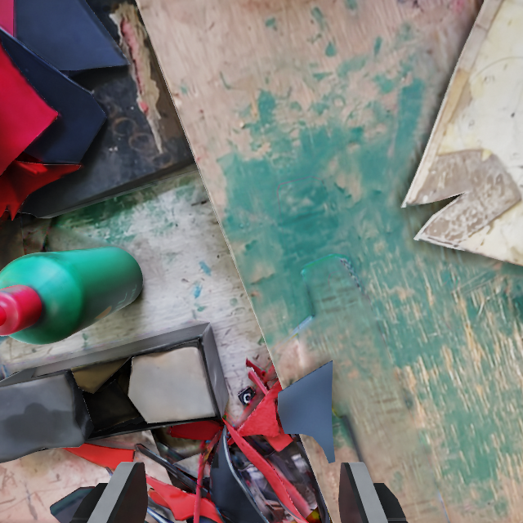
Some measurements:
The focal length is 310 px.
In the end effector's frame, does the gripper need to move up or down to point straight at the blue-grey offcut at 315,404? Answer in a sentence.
To aim directly at the blue-grey offcut at 315,404, the end effector must shift, in its own frame, down.
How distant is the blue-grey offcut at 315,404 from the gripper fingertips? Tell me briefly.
approx 11.8 centimeters
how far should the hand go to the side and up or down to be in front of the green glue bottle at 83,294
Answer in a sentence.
The move is 9.8 centimeters left and 3.5 centimeters up.
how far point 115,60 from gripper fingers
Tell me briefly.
About 26.8 centimeters straight-line.
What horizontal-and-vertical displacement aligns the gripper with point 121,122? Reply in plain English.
9.9 centimeters left and 14.5 centimeters up to line up with point 121,122.
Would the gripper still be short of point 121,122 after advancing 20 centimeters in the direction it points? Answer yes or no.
no
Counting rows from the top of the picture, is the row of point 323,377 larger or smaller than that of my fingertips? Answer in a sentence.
The row number is smaller for point 323,377.
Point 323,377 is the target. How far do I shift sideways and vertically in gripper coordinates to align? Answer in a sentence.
The alignment correction needed for point 323,377 in the gripper frame is 4.8 centimeters right and 2.7 centimeters down.
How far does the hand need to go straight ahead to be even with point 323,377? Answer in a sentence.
That'd be 10.2 centimeters.
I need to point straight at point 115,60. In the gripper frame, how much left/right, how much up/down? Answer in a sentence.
To line the gripper up with point 115,60 in its own frame, it should move 9.9 centimeters left and 18.7 centimeters up.
